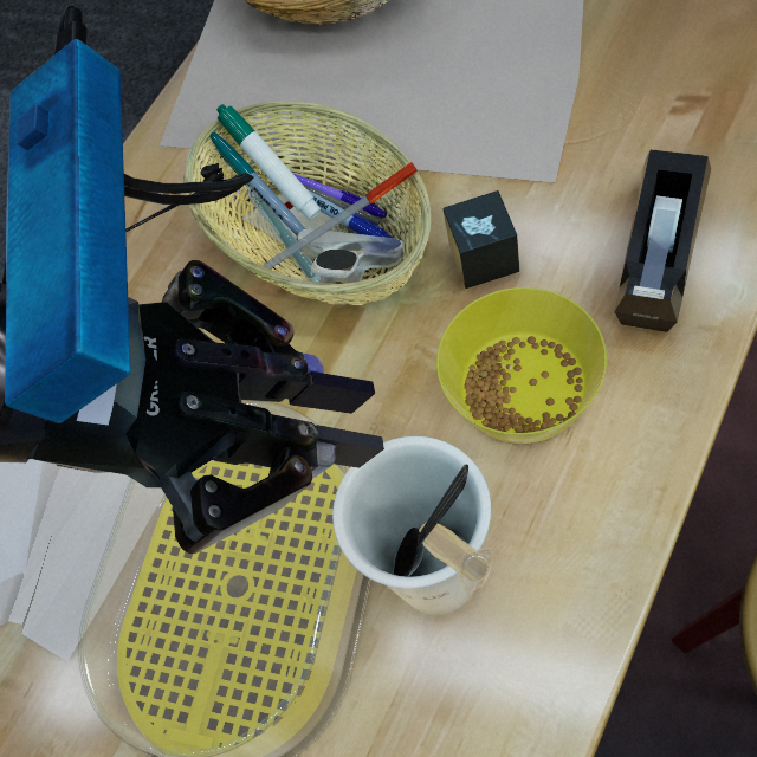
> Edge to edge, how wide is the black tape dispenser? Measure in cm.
4.7
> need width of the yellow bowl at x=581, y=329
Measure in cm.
11.8
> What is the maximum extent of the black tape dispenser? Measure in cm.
13.7
